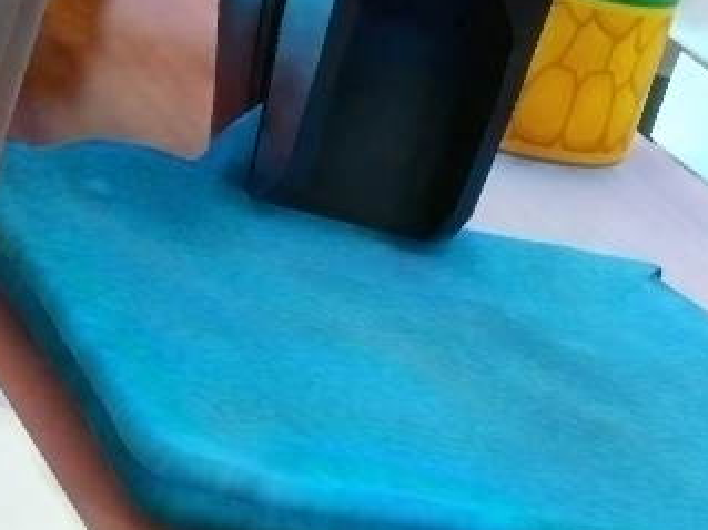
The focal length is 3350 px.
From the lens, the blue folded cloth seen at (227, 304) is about 14.3in away.
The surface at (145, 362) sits 13.1in from the camera.
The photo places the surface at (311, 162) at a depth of 16.2in.
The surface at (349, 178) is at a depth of 16.3in.
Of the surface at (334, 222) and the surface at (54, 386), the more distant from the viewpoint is the surface at (334, 222).
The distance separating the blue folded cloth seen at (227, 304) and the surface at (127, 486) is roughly 2.1in.
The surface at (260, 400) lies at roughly 13.1in from the camera.
